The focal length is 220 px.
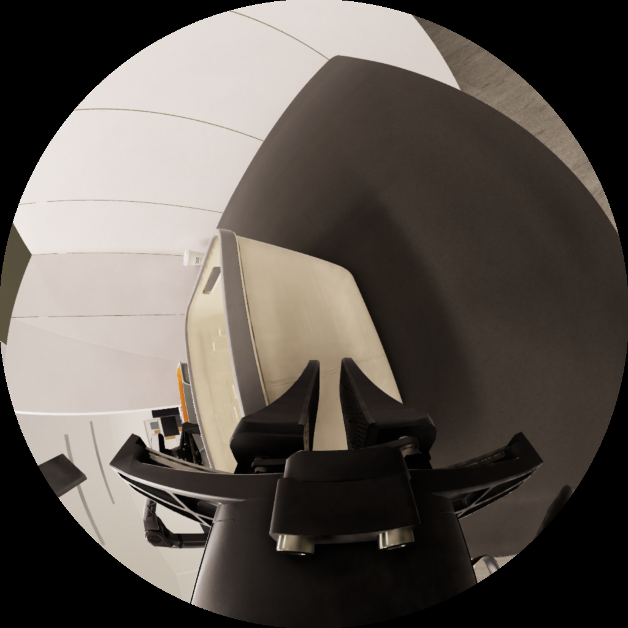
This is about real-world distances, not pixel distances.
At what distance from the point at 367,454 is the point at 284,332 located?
0.153m

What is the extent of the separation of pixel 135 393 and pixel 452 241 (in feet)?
3.657

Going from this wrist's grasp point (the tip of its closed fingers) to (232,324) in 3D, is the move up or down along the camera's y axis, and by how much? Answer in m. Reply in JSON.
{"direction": "up", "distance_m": 0.026}

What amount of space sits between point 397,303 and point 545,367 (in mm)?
199

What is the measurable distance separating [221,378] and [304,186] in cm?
40.8

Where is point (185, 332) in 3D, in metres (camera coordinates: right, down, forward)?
(-0.225, 0.032, 0.334)

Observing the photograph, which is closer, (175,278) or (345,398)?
(345,398)

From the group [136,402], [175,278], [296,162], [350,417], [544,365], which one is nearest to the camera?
[350,417]

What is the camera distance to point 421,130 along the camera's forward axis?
0.204 metres

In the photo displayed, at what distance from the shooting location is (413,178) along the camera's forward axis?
0.229m

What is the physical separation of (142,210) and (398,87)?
100.9 cm

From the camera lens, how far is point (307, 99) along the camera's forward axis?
395 mm

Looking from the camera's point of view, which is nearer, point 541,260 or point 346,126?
point 541,260

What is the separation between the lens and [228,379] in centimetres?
34.3

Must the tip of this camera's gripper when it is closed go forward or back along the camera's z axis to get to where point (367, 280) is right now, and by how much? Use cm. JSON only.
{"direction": "forward", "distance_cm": 17.1}

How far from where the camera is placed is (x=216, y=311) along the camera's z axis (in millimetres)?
366

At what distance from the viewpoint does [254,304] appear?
0.562ft

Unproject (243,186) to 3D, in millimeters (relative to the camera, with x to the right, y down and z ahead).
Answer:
(-256, -465, 671)

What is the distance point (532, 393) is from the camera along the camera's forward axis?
0.427 feet

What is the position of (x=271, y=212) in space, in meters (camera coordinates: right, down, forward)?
(-0.108, -0.258, 0.505)

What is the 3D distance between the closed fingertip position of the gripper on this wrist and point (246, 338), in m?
0.064

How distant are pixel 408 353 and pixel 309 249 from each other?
0.833 ft

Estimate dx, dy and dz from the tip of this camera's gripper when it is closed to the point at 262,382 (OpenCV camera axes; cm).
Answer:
(-4.4, 1.4, 1.6)

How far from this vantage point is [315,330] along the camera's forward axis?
0.667 ft

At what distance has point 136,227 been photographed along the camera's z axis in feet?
2.399

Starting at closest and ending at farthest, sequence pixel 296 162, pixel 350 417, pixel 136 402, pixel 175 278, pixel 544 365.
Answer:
pixel 350 417 → pixel 544 365 → pixel 296 162 → pixel 136 402 → pixel 175 278

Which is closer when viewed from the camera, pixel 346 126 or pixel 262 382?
pixel 262 382
